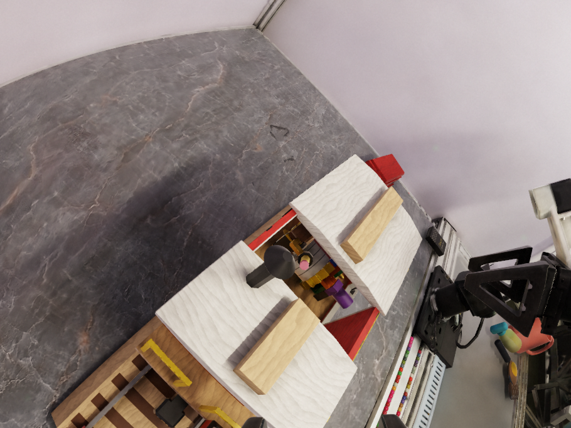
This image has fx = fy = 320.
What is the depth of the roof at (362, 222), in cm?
29.8
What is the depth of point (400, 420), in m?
0.08
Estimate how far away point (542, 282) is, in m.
0.23
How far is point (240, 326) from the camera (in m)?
0.17
